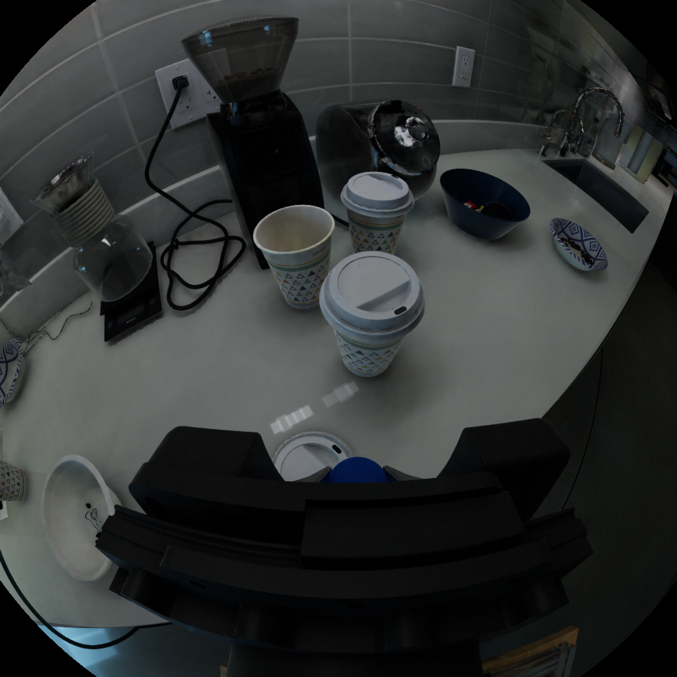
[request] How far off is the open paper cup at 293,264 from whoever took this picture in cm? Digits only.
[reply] 29
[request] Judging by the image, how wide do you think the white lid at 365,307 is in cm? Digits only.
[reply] 9
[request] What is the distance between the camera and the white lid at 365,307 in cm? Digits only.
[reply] 22
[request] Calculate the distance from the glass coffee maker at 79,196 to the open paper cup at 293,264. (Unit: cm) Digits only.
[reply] 32
